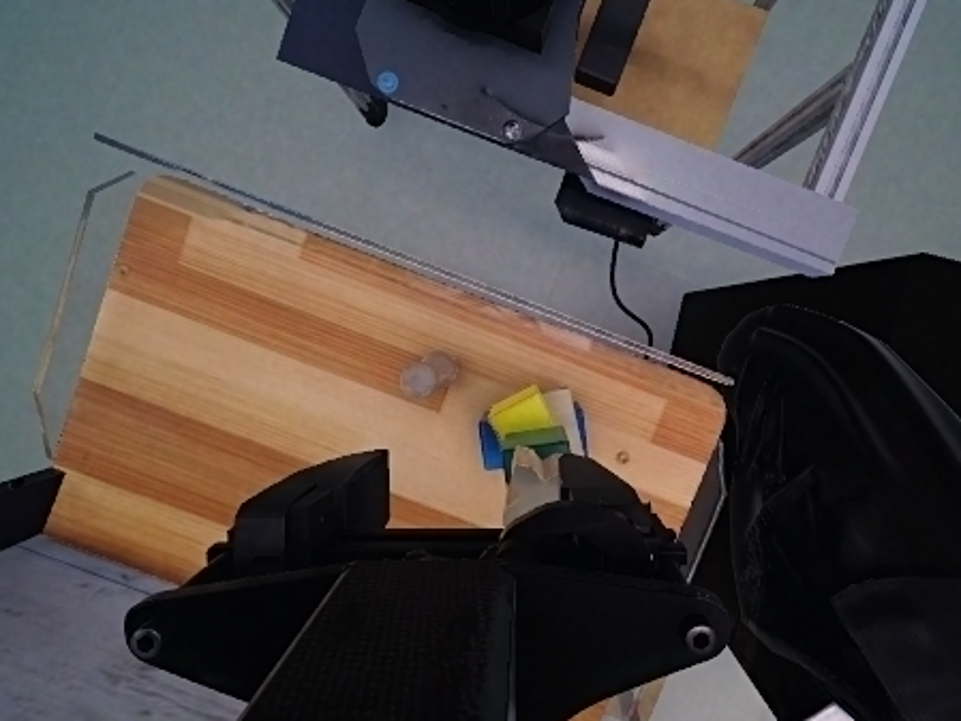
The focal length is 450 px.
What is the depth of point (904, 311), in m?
0.336
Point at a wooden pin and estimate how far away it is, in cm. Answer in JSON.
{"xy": [433, 379], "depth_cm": 23.2}
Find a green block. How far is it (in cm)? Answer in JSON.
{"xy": [544, 439], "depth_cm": 19.9}
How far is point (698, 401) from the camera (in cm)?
28.9
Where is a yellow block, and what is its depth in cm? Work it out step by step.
Pixel: (512, 420)
Edges: (494, 430), (545, 404)
Size in pixels = √((545 - 494)² + (430 - 404)²) = 57 px
Real size ≈ 2.8 cm
Depth = focal length × real size / size in pixels = 450 × 2.8 / 57 = 22.1 cm
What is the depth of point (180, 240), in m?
0.283
